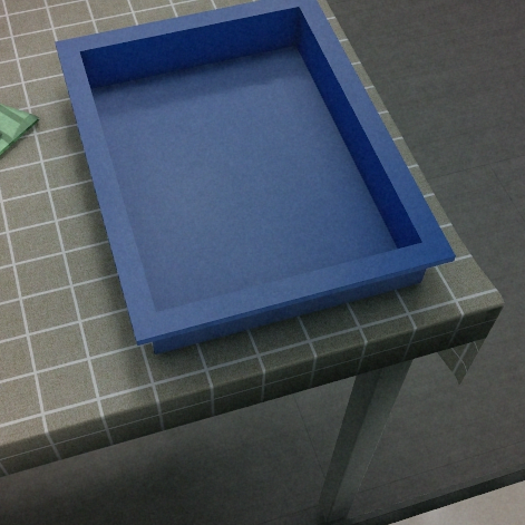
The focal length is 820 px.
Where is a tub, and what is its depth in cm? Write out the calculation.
Location: (195, 173)
Endpoints: (98, 200), (383, 122)
Size in pixels = sqrt((383 - 98)**2 + (200 - 122)**2) = 295 px
True size ~ 28.4 cm
Distance = focal length * true size / size in pixels = 820 * 28.4 / 295 = 78.9 cm
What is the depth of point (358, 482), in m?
1.231
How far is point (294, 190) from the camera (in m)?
0.819
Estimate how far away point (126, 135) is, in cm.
85.7
